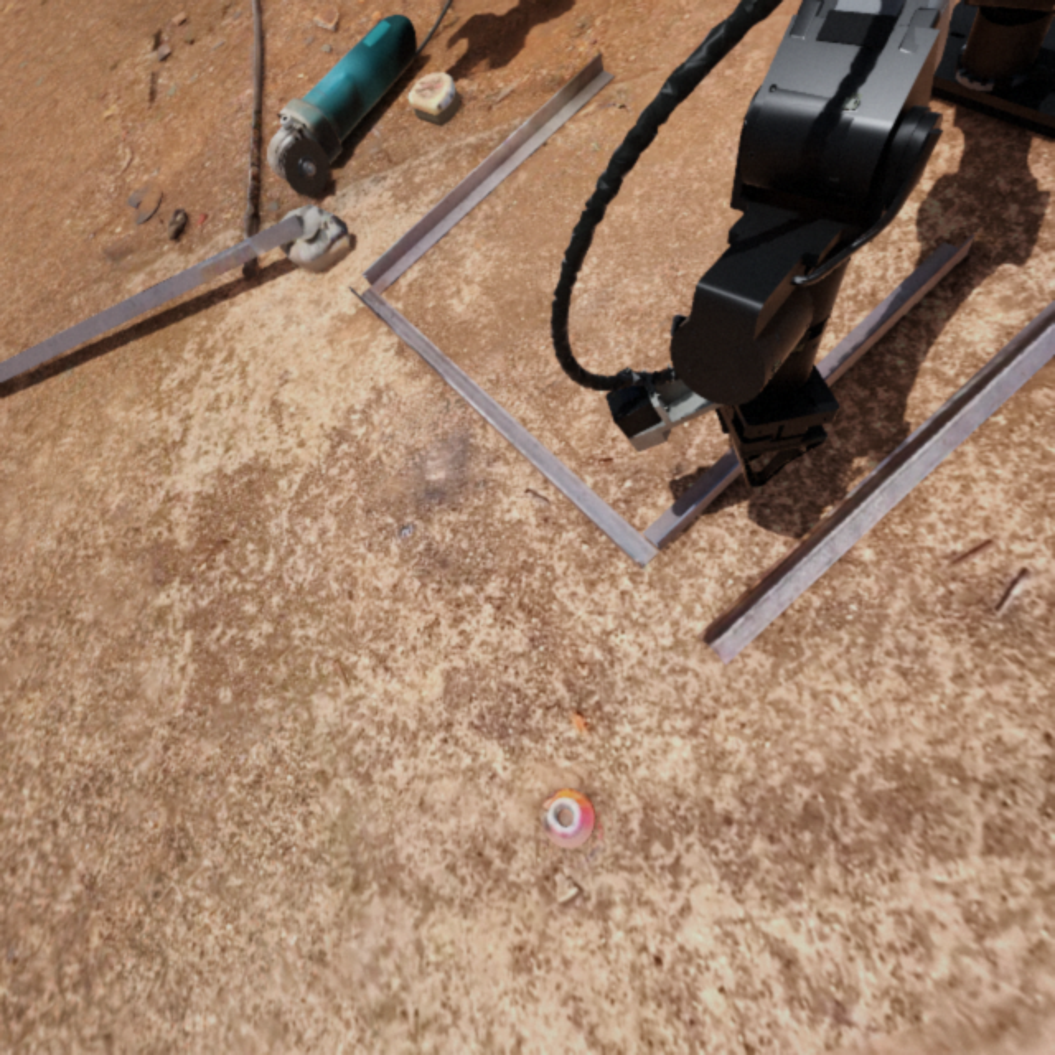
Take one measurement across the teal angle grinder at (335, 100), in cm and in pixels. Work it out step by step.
Physical span ≈ 29.6 cm
Edge pixels: (281, 177), (397, 14)
Apparent span = √((397 − 281)² + (177 − 14)²) = 200 px
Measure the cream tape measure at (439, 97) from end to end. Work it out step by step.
Physical span ≈ 6.8 cm
Edge pixels: (413, 110), (456, 89)
Apparent span = √((456 − 413)² + (110 − 89)²) = 48 px
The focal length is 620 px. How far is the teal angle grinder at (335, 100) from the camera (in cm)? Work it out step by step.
Distance from the camera = focal length × physical span / apparent span = 620 × 29.6 / 200 = 91.8 cm
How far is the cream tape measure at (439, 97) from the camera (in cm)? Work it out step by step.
Distance from the camera = focal length × physical span / apparent span = 620 × 6.8 / 48 = 87.8 cm
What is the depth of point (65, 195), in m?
1.13
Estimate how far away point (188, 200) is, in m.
1.01
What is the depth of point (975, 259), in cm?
58.6
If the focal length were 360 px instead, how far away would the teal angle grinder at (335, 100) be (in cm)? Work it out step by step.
Distance from the camera = focal length × physical span / apparent span = 360 × 29.6 / 200 = 53.3 cm
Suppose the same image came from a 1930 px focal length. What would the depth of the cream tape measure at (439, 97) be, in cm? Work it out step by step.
Distance from the camera = focal length × physical span / apparent span = 1930 × 6.8 / 48 = 273.4 cm
